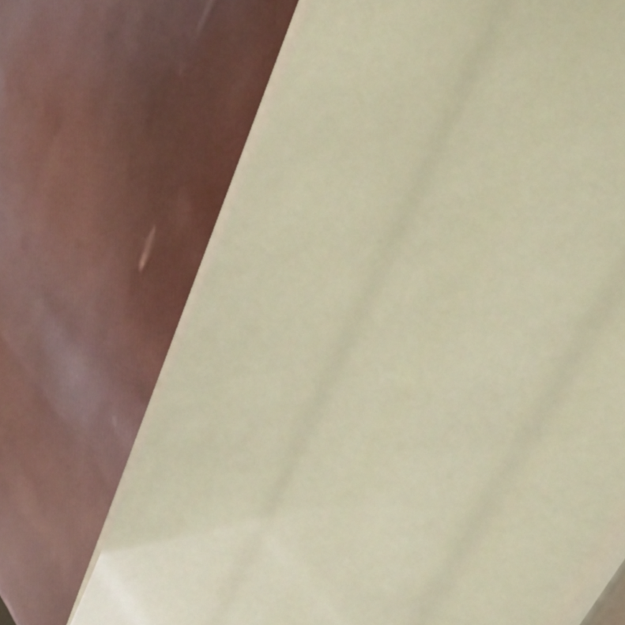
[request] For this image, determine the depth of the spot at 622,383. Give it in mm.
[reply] I'd estimate 77 mm.
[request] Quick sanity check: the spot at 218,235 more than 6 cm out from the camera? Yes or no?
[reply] yes
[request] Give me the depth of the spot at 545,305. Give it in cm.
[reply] I'd say 8.2 cm.
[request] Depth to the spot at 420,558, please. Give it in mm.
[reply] That's 92 mm.
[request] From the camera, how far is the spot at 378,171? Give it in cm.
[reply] Approximately 9.6 cm.
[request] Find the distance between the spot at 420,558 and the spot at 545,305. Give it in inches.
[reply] Just about 1.1 in.
